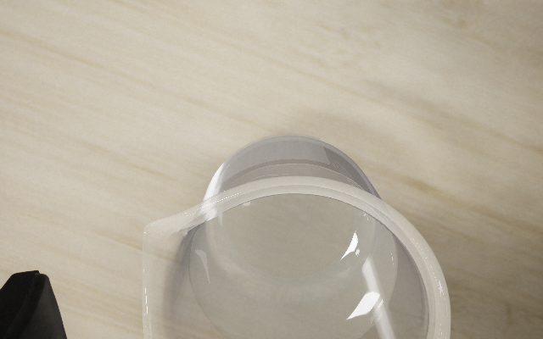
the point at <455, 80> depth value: 148 mm.
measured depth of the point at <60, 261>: 158 mm.
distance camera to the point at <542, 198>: 154 mm.
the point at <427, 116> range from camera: 149 mm.
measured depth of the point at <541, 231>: 155 mm.
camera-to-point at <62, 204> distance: 155 mm.
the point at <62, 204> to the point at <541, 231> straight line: 122 mm.
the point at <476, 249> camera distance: 156 mm.
